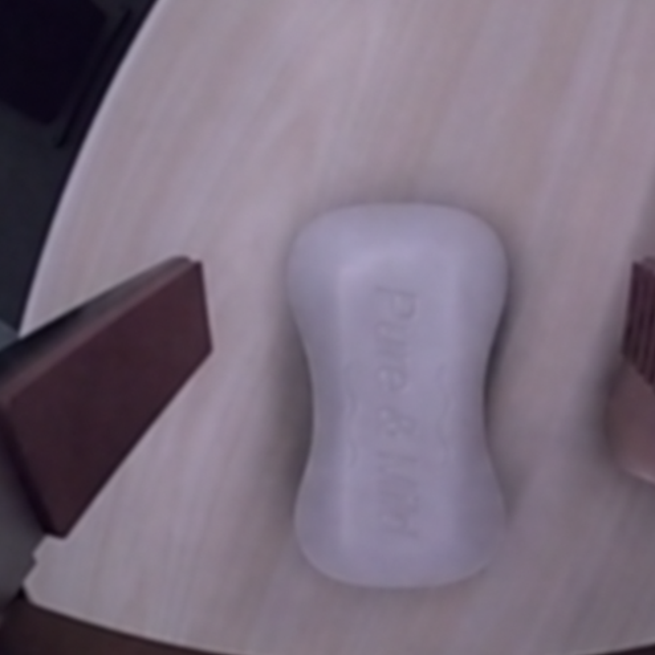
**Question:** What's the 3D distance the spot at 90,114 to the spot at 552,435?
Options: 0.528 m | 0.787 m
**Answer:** 0.528 m

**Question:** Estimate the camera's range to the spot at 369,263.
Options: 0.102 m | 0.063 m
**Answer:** 0.102 m

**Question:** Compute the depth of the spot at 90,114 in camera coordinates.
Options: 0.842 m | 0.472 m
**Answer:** 0.472 m

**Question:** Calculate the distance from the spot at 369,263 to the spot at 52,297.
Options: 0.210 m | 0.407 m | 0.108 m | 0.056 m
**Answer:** 0.108 m

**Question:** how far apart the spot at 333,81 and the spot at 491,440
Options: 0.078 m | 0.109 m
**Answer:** 0.109 m

